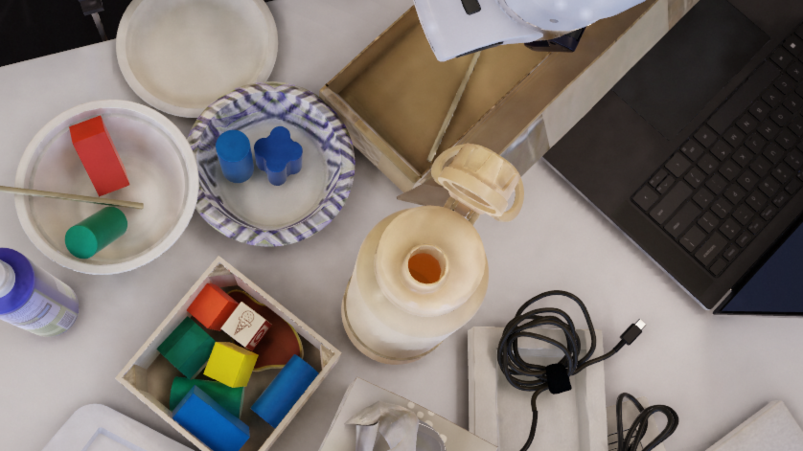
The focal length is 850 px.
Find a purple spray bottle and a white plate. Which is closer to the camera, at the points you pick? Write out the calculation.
Purple spray bottle: pixel (53, 307), depth ≈ 68.5 cm
White plate: pixel (175, 33), depth ≈ 81.7 cm
Depths: 68.5 < 81.7
Closer: purple spray bottle
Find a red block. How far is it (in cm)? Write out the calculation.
Location: (100, 162)
Edges: (83, 121), (114, 190)
Apparent size = √((114 - 83)² + (190 - 121)²) = 76 px
Actual size ≈ 6.5 cm
Distance from the camera = focal length × actual size / apparent size = 850 × 6.5 / 76 = 72.7 cm
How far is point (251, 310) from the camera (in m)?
0.710
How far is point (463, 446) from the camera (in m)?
0.613
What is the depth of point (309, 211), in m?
0.777
